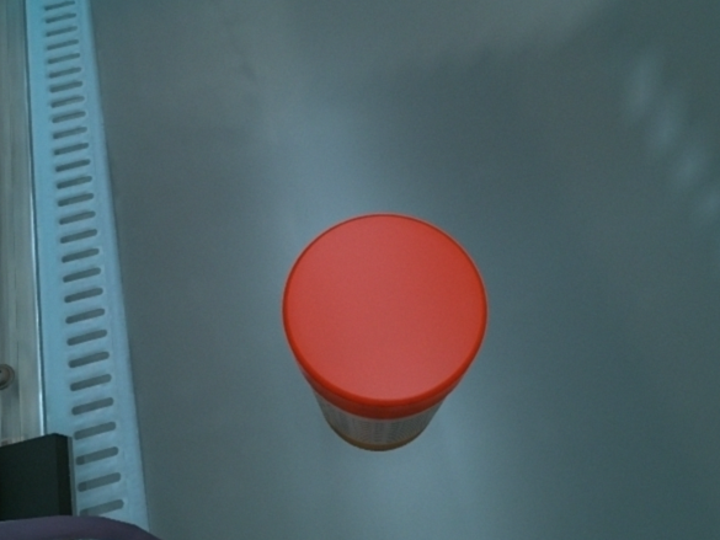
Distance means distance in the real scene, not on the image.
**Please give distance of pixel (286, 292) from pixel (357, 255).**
0.8 inches

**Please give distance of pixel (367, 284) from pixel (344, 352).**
0.7 inches

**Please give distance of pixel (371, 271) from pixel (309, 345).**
1.0 inches

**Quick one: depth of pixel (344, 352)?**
5.3 inches

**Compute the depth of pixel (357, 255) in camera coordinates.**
5.8 inches

